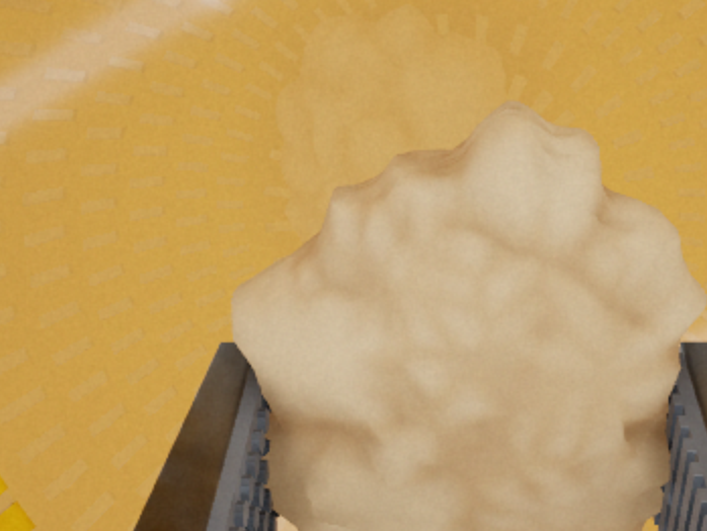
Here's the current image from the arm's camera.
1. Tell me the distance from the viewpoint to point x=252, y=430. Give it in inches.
4.9
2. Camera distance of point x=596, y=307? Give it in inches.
4.5
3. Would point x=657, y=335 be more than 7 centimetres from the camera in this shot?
Yes
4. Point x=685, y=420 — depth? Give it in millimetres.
119
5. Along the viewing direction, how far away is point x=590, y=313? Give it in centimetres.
11.4
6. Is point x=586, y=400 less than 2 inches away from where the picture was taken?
No
